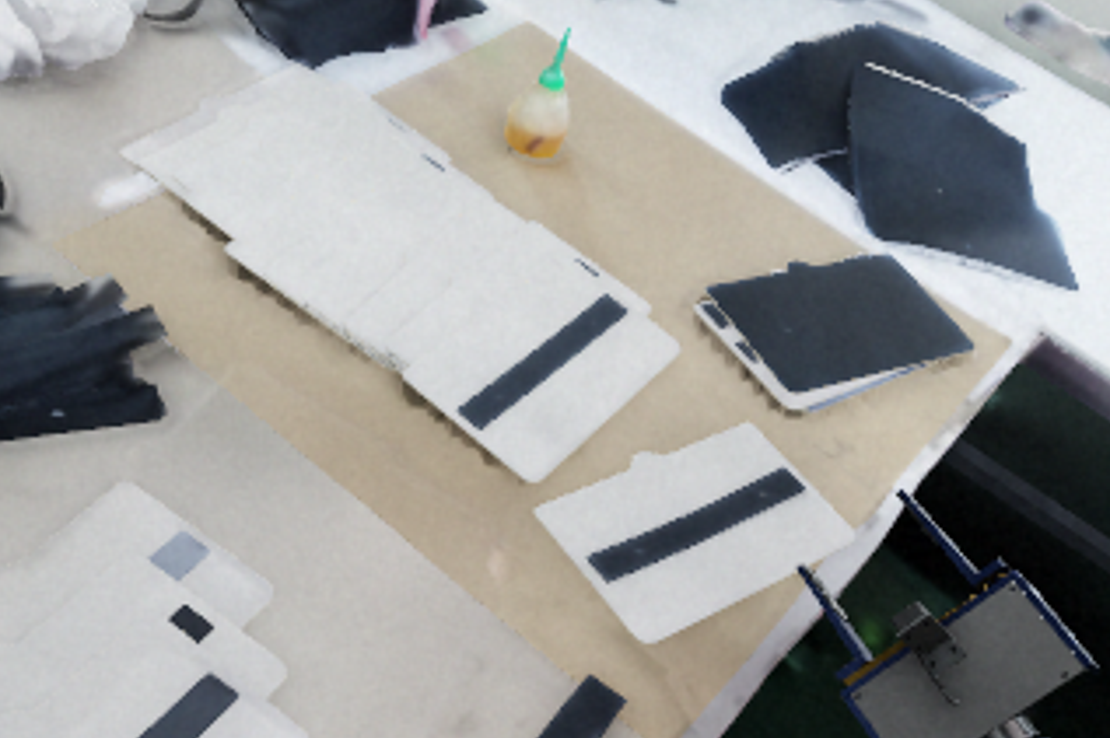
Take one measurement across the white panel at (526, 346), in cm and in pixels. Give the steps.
Actual size: about 17.4 cm
Edges: (483, 301), (601, 426)
Apparent size = sqrt((601 - 483)^2 + (426 - 301)^2) = 172 px
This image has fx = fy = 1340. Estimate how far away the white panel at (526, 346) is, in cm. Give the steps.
Distance = focal length * actual size / apparent size = 1340 * 17.4 / 172 = 135.6 cm
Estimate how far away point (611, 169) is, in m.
1.546
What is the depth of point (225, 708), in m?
0.972
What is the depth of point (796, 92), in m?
1.724
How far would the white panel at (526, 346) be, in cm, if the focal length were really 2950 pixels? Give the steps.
Distance = focal length * actual size / apparent size = 2950 * 17.4 / 172 = 298.4 cm
